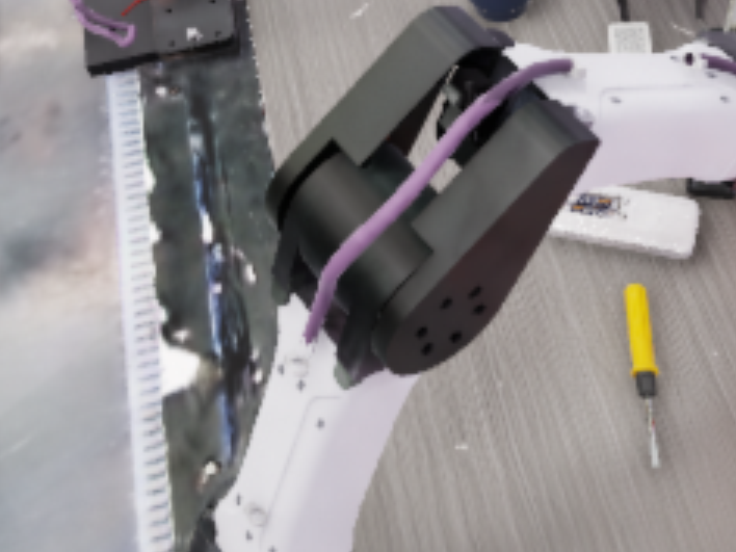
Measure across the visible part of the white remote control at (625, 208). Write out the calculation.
Real size: about 4.8 cm
Edges: (619, 245), (629, 187)
Size in the image = sqrt((629 - 619)^2 + (245 - 187)^2) = 59 px
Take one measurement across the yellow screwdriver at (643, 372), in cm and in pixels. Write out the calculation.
Real size: about 13.6 cm
Edges: (636, 284), (652, 467)
Size in the image = sqrt((652 - 636)^2 + (467 - 284)^2) = 184 px
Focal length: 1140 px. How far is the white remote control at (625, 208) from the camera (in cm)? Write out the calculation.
Distance from the camera = focal length * real size / size in the image = 1140 * 4.8 / 59 = 92.7 cm
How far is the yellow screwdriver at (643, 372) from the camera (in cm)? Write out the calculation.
Distance from the camera = focal length * real size / size in the image = 1140 * 13.6 / 184 = 84.3 cm
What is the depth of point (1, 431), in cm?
82.3
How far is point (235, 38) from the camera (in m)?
1.015
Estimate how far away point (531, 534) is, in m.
0.763
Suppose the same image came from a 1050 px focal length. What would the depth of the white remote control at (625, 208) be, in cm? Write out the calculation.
Distance from the camera = focal length * real size / size in the image = 1050 * 4.8 / 59 = 85.4 cm
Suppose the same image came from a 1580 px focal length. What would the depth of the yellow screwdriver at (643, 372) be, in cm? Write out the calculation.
Distance from the camera = focal length * real size / size in the image = 1580 * 13.6 / 184 = 116.8 cm
